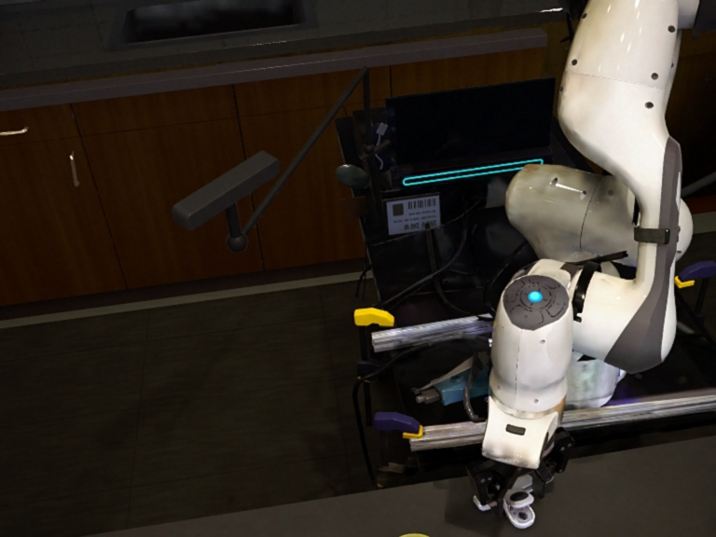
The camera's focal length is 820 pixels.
Pick the farther one: point <650, 289> or point <317, 308>.
point <317, 308>

Point <544, 286> is how far from the camera (meters)? Digits only.
0.86

What's the distance from my viewpoint to point <92, 466> (meters)? Digits only.
2.36

